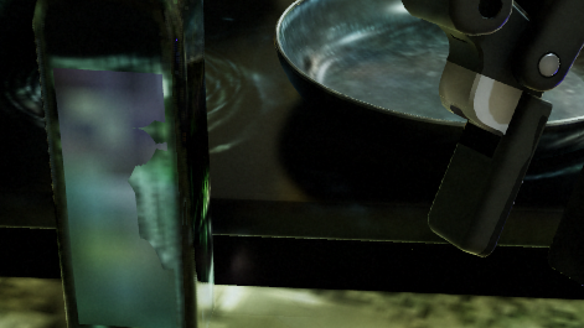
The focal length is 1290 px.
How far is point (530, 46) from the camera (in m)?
0.27
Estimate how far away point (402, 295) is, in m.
0.82
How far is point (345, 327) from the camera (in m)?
0.79
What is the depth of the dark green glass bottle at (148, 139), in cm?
72.1
